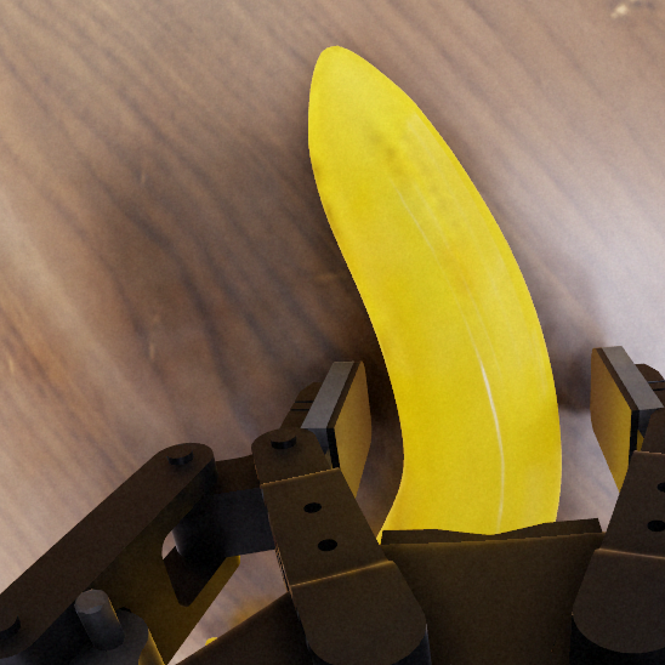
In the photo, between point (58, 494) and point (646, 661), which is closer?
point (646, 661)

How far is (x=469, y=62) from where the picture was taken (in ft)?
0.497

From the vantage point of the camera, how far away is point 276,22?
0.527ft

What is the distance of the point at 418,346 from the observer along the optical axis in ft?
0.428

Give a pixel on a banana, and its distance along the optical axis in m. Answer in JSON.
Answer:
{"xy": [482, 478], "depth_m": 0.128}

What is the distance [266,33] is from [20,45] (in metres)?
0.086

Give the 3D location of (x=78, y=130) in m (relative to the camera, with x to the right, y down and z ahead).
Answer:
(-0.077, -0.057, 0.175)

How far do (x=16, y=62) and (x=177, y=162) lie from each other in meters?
0.072

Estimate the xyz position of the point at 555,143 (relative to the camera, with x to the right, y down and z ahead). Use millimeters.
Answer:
(55, -47, 149)

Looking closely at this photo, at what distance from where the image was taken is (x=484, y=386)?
0.125 metres

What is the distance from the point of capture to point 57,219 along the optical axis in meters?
0.178

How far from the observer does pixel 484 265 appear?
0.129 meters

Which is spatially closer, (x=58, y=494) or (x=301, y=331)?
(x=301, y=331)

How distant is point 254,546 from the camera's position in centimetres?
11.5

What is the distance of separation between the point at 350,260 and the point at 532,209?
1.96 inches

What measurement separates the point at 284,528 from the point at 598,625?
4.2cm

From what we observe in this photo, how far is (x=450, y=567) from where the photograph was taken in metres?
0.079
